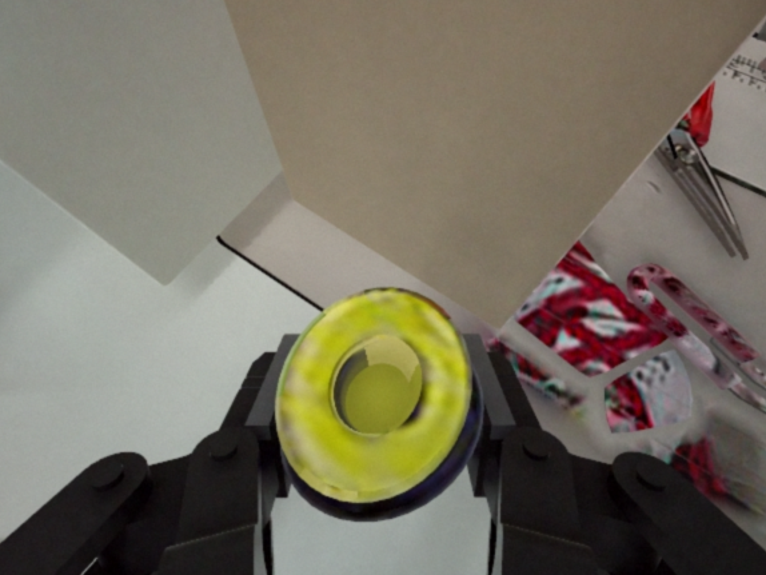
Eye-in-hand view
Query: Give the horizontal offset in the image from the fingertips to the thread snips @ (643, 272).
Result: 4.7 in to the right
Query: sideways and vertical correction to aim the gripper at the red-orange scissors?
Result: 6.3 in to the right, 1.4 in up
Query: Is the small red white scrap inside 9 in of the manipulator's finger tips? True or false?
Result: true
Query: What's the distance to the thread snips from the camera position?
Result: roughly 7.3 in
